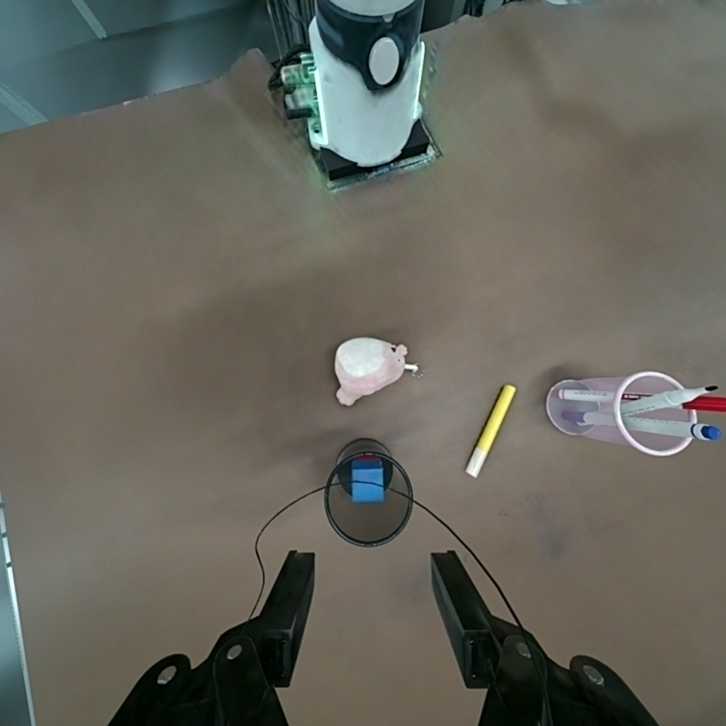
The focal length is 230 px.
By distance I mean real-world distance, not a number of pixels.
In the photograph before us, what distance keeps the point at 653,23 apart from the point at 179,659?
1.028 m

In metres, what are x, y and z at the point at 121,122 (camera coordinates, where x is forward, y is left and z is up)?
(0.384, 0.406, 0.404)

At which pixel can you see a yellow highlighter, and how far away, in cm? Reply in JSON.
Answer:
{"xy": [508, 391], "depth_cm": 33.1}

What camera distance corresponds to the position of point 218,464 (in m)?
0.322

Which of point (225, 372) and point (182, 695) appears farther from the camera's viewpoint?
point (225, 372)

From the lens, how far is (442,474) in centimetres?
32.7

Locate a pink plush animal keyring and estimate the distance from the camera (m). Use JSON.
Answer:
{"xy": [371, 369], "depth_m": 0.275}

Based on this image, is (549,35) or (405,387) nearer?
(405,387)

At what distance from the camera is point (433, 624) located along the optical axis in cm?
30.4

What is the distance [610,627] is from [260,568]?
477 mm

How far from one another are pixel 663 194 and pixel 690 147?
0.113 meters

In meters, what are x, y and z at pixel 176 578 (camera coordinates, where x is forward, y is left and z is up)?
(0.304, 0.248, -0.287)

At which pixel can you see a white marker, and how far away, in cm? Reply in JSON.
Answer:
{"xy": [702, 430], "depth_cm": 20.0}

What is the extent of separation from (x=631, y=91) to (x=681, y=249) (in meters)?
0.309

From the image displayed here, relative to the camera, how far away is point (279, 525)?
1.031 feet

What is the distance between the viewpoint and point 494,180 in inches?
15.20

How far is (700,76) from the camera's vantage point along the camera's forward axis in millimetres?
422

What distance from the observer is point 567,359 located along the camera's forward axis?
35.2cm

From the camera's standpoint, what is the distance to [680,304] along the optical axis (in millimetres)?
366

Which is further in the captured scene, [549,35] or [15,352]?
[549,35]
